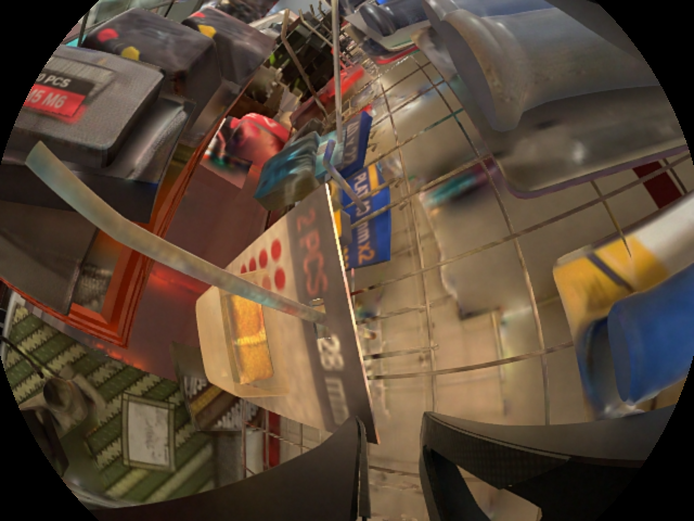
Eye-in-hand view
the wire wall grid at (540, 339) camera depth:
7 centimetres
3D dist the wire wall grid at (540, 339) to the wall hook at (108, 217):
12 centimetres
the spot at (383, 64)/the wall hook at (108, 217) farther from lens:
The spot at (383, 64)
